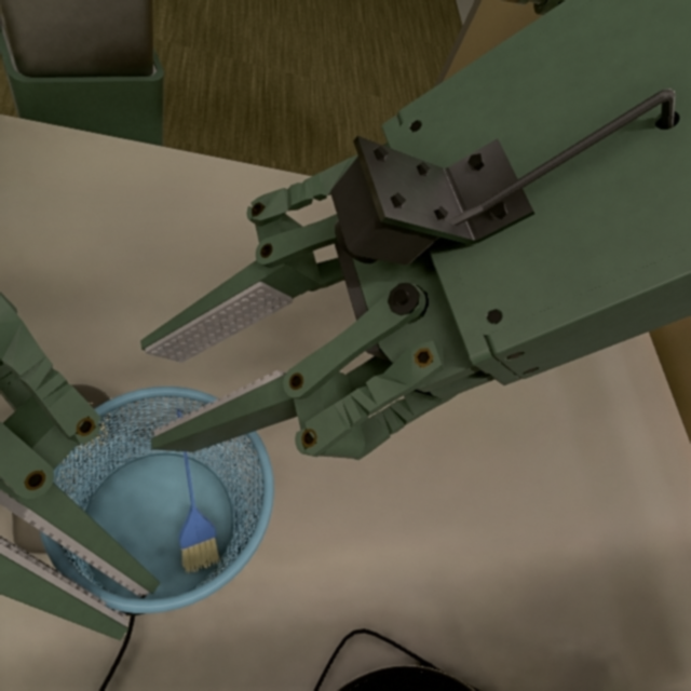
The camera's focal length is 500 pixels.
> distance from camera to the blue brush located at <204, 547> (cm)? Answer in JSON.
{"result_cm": 27.6}
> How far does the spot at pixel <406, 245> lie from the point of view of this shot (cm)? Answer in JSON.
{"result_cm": 13.9}
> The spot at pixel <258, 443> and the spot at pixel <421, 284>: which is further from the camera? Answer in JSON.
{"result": "spot at pixel <258, 443>"}
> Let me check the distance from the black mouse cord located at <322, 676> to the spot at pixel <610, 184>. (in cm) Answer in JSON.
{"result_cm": 35.3}
